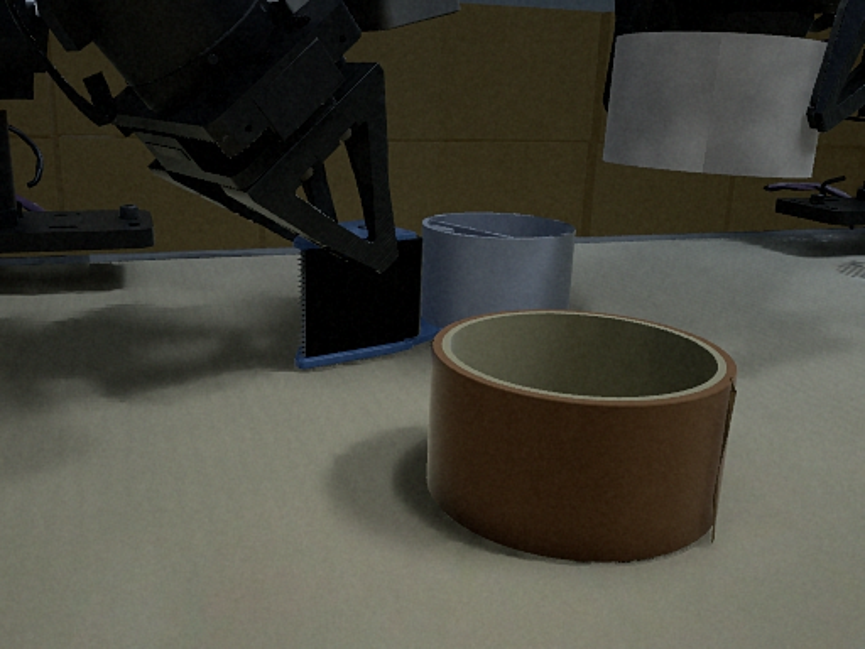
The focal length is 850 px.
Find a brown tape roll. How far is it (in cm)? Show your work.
Position in the image: (541, 418)
Edges: (429, 424), (726, 447)
Apparent size = √((726 - 429)² + (447 - 424)²) = 298 px
True size ≈ 7.9 cm
Depth = focal length · true size / apparent size = 850 · 7.9 / 298 = 22.5 cm
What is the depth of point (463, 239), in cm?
37.4
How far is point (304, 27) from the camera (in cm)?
27.6
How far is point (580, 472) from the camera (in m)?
0.21
